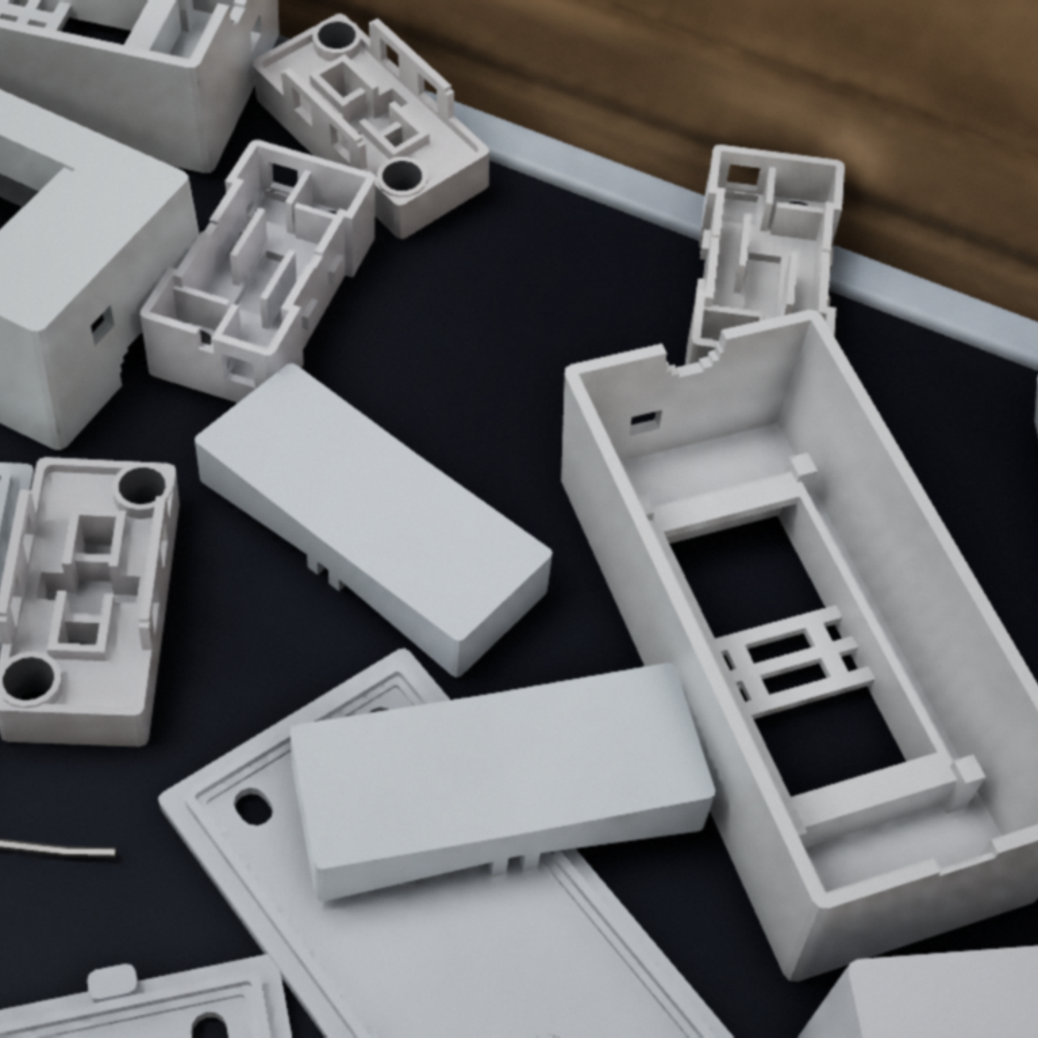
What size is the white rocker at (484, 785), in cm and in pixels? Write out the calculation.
Physical size ≈ 4.7 cm
Opposite edges: (301, 816), (701, 749)
Apparent size = √((701 - 301)² + (816 - 749)²) = 406 px
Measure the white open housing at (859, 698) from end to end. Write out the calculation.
Physical size ≈ 8.0 cm
Opposite edges: (705, 356), (962, 926)
Apparent size = √((962 - 705)² + (926 - 356)²) = 625 px
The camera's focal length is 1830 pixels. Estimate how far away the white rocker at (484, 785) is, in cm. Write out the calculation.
Depth = focal length × physical size / apparent size = 1830 × 4.7 / 406 = 21.2 cm
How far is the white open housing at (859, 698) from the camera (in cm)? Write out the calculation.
Depth = focal length × physical size / apparent size = 1830 × 8.0 / 625 = 23.4 cm
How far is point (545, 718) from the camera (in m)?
0.214
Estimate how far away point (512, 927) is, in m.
0.210
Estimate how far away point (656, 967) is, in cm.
20.6
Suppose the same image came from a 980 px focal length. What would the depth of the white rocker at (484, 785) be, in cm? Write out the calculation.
Depth = focal length × physical size / apparent size = 980 × 4.7 / 406 = 11.3 cm
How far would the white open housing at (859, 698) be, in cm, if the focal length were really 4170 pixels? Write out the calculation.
Depth = focal length × physical size / apparent size = 4170 × 8.0 / 625 = 53.4 cm
